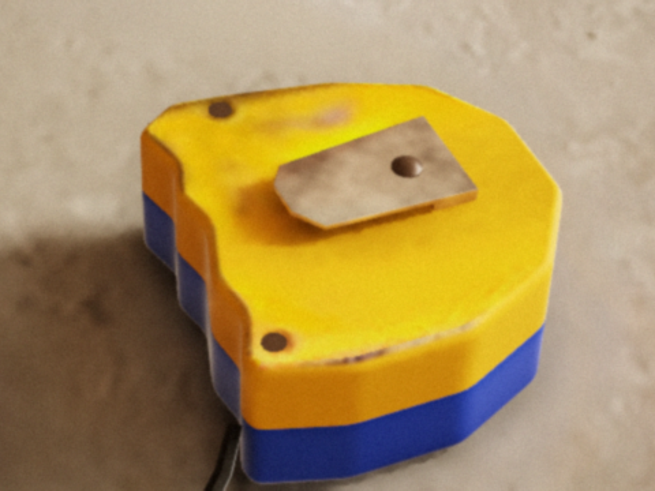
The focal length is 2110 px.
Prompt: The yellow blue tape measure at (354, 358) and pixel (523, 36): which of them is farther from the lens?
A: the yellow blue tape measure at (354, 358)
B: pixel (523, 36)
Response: B

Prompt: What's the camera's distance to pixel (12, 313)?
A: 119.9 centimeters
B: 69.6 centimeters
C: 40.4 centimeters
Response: C

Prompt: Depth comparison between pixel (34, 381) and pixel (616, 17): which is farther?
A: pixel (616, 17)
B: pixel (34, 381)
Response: A

